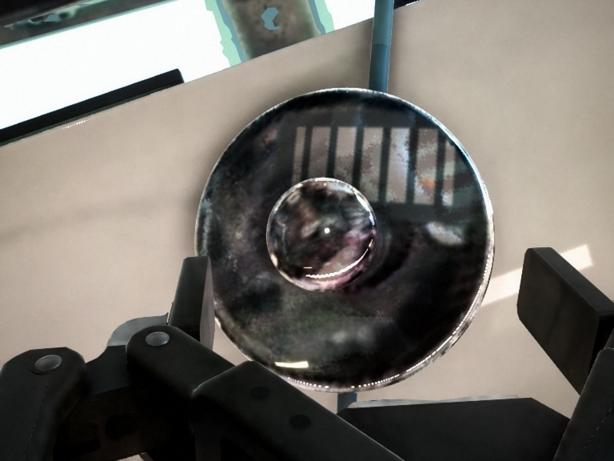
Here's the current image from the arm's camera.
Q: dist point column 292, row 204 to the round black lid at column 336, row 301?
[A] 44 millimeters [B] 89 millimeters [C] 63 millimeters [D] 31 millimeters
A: A
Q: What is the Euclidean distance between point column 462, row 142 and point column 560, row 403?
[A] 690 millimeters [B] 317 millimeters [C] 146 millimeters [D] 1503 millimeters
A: C
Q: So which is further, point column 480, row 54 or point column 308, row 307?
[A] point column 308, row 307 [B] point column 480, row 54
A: B
